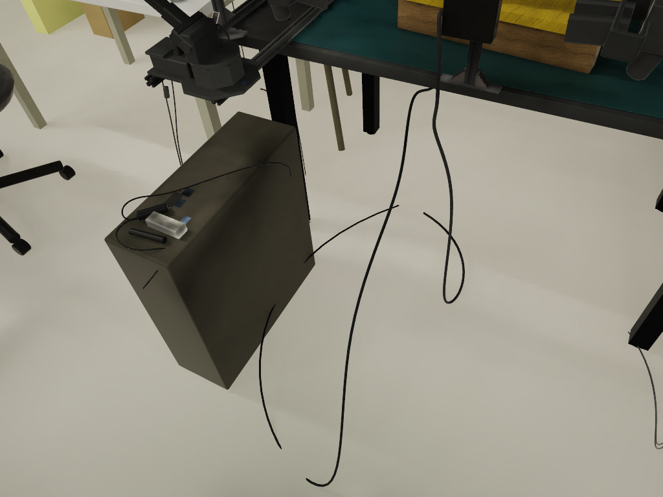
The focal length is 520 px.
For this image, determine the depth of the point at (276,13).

837 mm

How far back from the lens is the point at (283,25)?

1231 mm

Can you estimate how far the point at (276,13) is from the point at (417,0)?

393 mm

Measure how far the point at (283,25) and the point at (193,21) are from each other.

316 mm

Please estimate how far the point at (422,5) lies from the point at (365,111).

937 mm

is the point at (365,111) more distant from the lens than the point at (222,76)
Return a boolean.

true

